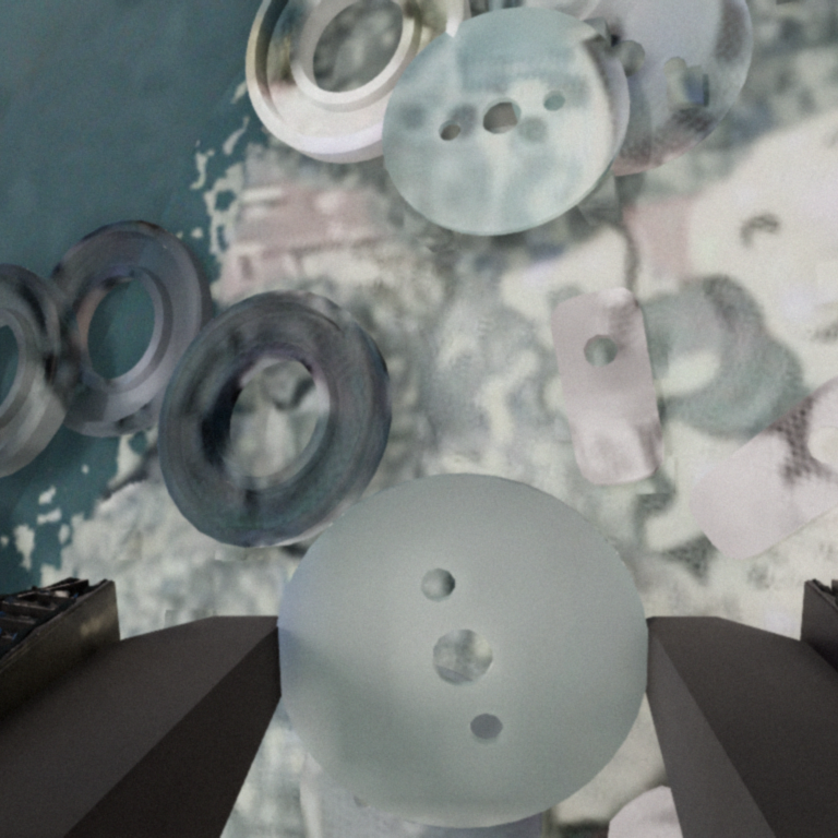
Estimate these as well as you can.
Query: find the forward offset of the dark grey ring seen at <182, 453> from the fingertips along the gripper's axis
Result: Around 53 mm forward.
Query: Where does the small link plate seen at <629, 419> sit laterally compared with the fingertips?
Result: 25 mm to the right, more or less.
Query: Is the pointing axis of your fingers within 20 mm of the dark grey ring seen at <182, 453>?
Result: no
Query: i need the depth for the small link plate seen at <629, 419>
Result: About 130 mm.
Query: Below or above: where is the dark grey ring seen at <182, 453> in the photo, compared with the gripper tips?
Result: In the photo, the dark grey ring seen at <182, 453> is above the gripper tips.
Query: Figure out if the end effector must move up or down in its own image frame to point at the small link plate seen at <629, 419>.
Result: Up from the camera's view.
